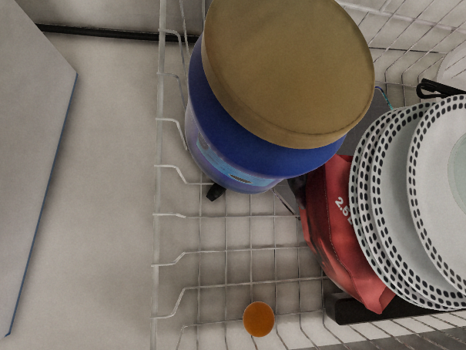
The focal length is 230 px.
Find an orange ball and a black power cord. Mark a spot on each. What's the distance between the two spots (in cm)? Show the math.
Orange ball: at (258, 311), depth: about 27.8 cm
Black power cord: at (105, 33), depth: about 30.6 cm
Gap in the image plane: about 40.5 cm
Depth gap = 30.6 - 27.8 = 2.8 cm
Total distance = sqrt(gap in the image plane^2 + depth gap^2) = sqrt(40.5^2 + 2.8^2) = 40.6 cm
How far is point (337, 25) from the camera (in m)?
0.20
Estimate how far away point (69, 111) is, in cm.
29.5
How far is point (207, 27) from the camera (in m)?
0.17
